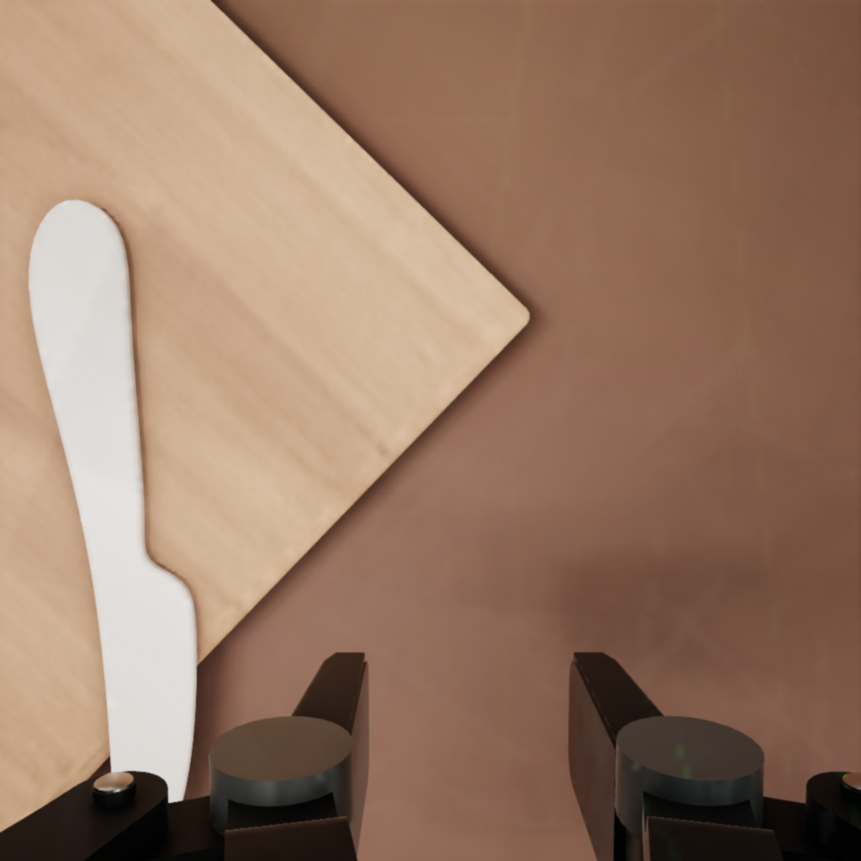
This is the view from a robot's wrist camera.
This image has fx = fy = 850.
How far in the gripper's pointing direction does the white knife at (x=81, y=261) lie beyond the fingertips?
[A] 1.6 inches
[B] 11.8 inches
[C] 3.1 inches
[D] 6.1 inches
[C]
how far forward along the tool axis is pixel (x=793, y=377) relative to the finger tips
[A] 3.9 inches
[B] 2.0 inches
[C] 7.6 inches
[A]
Is the white knife on the left or right of the gripper as seen in the photo?
[A] right
[B] left
[B]
what move, relative to the hand itself, reaches pixel (x=161, y=449)
[A] 3.1 inches to the right, 1.5 inches up, 3.2 inches forward
[B] 3.1 inches to the right, 1.5 inches down, 3.2 inches forward
[C] 3.1 inches to the left, 1.5 inches up, 3.2 inches forward
[D] 3.1 inches to the left, 1.5 inches down, 3.2 inches forward
[C]
Verify: TCP axis passes within 1.9 inches of pixel (x=793, y=377).
[A] No
[B] Yes
[A]
From fingertips to pixel (x=743, y=594), what's the distance?
[A] 1.0 inches
[B] 1.7 inches
[C] 2.9 inches
[D] 5.0 inches
[D]
